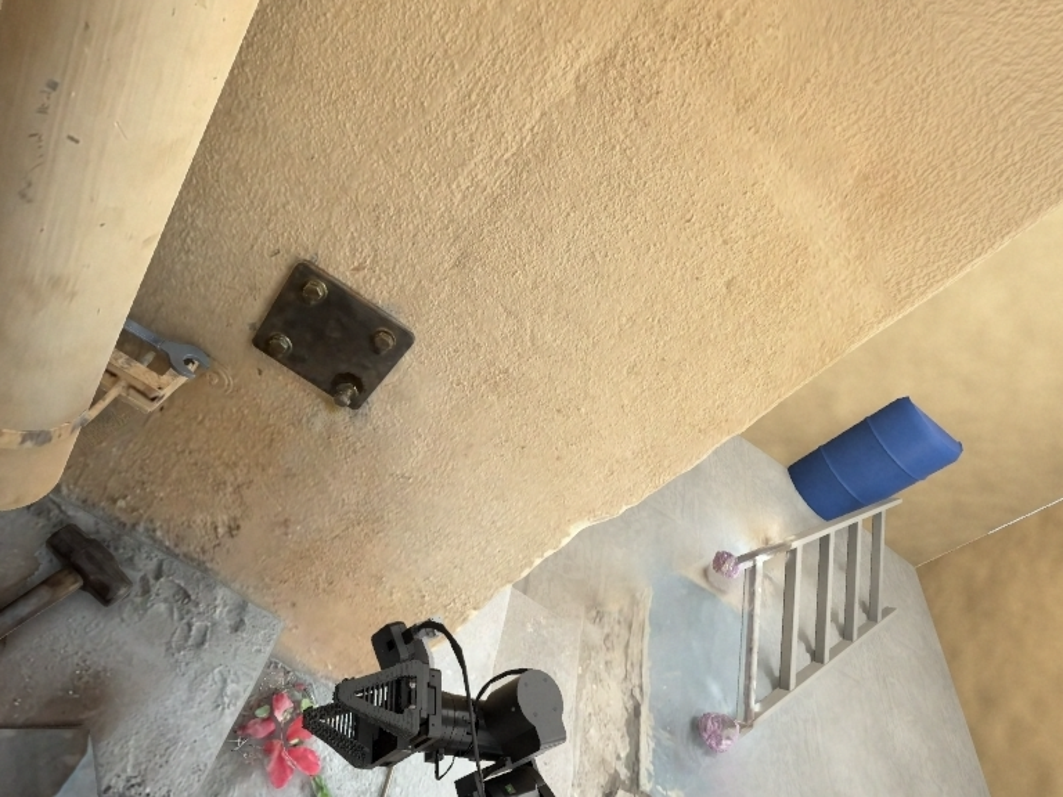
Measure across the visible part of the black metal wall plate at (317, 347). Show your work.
Real span ≈ 11.5 cm
Edge pixels: (275, 301), (387, 374)
Span in the image = √((387 − 275)² + (374 − 301)²) = 134 px
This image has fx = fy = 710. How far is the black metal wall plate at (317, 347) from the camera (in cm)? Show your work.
Depth = focal length × real span ÷ span in the image = 710 × 11.5 ÷ 134 = 60.9 cm
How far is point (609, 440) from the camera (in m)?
0.672
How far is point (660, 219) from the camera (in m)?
0.530
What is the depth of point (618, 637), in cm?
212.4
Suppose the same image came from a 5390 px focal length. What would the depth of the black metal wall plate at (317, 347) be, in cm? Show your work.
Depth = focal length × real span ÷ span in the image = 5390 × 11.5 ÷ 134 = 462.6 cm
